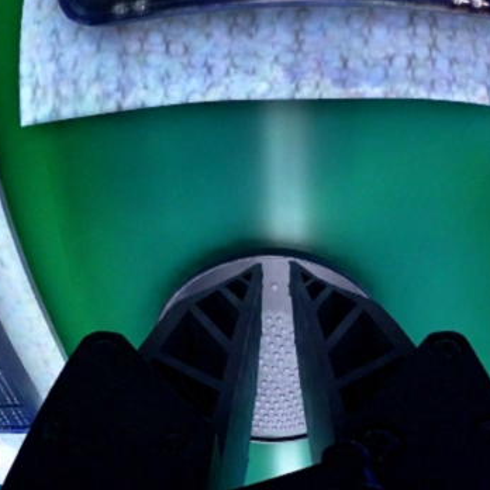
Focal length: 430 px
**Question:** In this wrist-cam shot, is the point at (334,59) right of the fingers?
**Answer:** Yes

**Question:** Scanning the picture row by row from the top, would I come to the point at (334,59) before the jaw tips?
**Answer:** Yes

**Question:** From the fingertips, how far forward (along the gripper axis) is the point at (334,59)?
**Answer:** Roughly 3.2 cm

